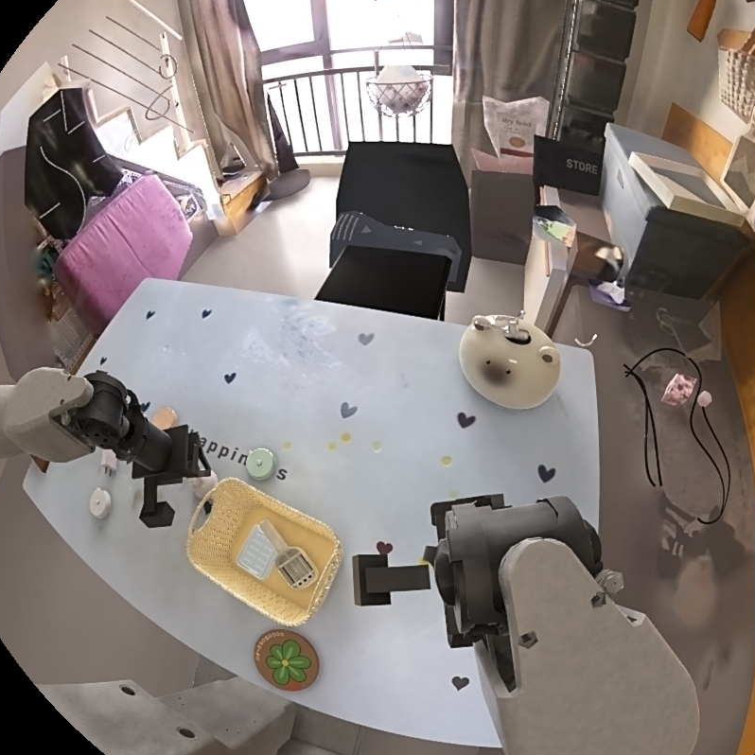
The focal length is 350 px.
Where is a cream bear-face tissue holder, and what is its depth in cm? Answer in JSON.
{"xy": [500, 346], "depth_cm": 51.4}
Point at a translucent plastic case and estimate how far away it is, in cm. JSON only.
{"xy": [259, 553], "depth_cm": 40.9}
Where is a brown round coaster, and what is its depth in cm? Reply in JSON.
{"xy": [299, 660], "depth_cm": 32.8}
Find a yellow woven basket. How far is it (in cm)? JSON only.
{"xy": [292, 535], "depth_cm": 44.4}
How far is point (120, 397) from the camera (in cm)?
28.6
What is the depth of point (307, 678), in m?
0.312
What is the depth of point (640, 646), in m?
0.088
